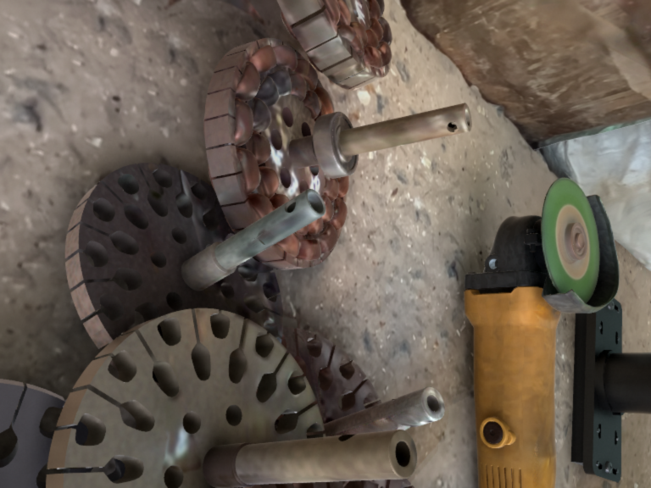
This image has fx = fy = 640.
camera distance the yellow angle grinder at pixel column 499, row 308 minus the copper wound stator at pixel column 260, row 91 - 16.6cm
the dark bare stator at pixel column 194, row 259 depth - 32.0cm
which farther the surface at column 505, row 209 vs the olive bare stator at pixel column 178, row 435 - the surface at column 505, row 209
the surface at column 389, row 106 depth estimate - 52.9cm
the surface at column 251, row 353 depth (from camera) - 30.8cm
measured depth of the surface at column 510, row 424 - 50.6cm
